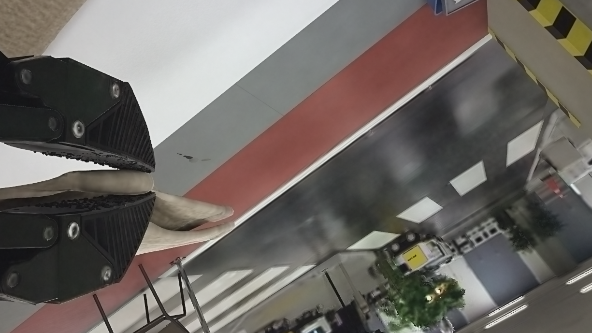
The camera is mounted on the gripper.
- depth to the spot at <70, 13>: 38.1 cm
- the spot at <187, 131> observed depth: 204.9 cm
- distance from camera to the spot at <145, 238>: 21.8 cm
